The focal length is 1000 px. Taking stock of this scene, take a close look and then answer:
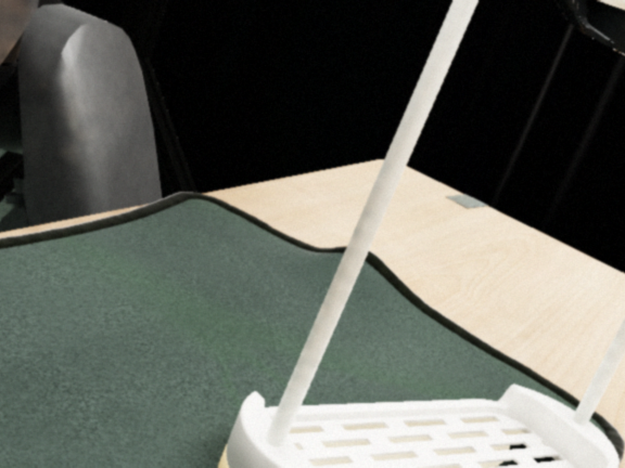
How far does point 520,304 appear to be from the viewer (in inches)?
24.07

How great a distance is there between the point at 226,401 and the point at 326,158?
1.768 m

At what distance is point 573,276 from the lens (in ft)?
2.318

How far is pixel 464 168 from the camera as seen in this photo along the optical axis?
1.946m

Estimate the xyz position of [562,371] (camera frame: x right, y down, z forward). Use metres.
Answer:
(0.133, 0.073, 0.538)

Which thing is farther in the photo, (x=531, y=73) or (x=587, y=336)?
(x=531, y=73)

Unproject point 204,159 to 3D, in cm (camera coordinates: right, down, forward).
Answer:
(-24.6, -16.9, 227.4)

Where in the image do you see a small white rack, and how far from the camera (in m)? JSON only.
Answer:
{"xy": [557, 430], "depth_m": 0.406}

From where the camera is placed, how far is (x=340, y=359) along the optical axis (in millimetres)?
441

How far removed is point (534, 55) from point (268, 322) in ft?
5.060

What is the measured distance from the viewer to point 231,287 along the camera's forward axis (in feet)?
1.539

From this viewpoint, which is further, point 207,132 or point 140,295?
point 207,132

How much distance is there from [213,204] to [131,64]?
146 mm

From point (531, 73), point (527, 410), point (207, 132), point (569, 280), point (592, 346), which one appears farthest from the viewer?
point (207, 132)

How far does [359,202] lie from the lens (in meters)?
0.690

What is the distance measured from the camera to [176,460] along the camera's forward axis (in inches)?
12.89

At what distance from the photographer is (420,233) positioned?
673 mm

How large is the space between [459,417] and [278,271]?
14.0cm
